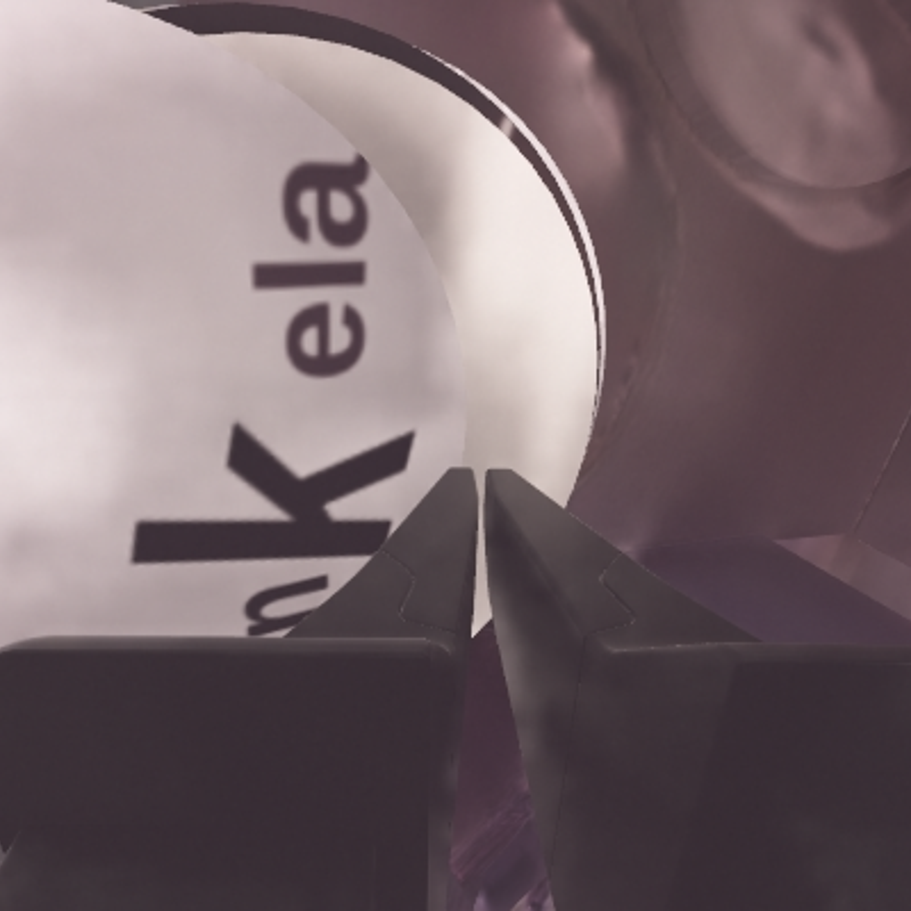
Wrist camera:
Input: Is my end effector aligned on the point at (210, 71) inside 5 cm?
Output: nope
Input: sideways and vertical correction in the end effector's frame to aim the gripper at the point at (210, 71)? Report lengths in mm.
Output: left 38 mm, then up 62 mm
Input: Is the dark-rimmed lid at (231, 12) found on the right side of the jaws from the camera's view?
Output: nope
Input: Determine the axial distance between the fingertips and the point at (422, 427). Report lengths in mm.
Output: 21 mm
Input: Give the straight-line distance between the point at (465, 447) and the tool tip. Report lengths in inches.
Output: 1.1 in
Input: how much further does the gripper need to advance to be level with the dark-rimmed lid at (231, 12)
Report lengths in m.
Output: 0.013 m
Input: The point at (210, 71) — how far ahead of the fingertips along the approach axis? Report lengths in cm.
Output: 0.6 cm
